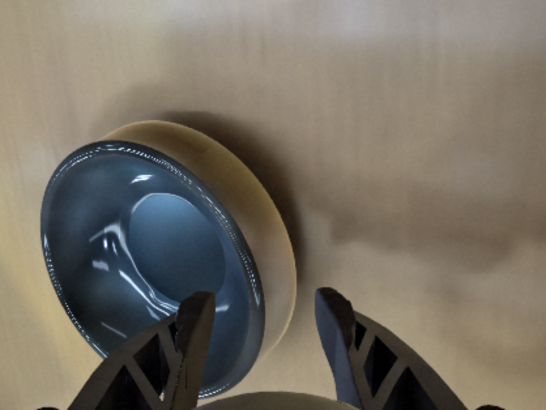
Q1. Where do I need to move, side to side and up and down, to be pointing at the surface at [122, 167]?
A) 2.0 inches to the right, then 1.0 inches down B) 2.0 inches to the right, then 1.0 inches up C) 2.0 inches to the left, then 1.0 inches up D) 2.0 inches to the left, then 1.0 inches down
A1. C) 2.0 inches to the left, then 1.0 inches up

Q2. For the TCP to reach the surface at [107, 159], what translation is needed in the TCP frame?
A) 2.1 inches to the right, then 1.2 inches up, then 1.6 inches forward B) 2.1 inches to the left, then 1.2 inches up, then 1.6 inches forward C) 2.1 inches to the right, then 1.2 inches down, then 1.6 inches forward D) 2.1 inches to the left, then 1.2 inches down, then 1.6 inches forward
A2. B) 2.1 inches to the left, then 1.2 inches up, then 1.6 inches forward

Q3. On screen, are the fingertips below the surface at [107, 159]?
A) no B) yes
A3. B) yes

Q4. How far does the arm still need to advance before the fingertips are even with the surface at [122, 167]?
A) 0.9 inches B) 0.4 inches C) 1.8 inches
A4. C) 1.8 inches

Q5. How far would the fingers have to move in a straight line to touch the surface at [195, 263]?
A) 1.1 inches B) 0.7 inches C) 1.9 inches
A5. C) 1.9 inches

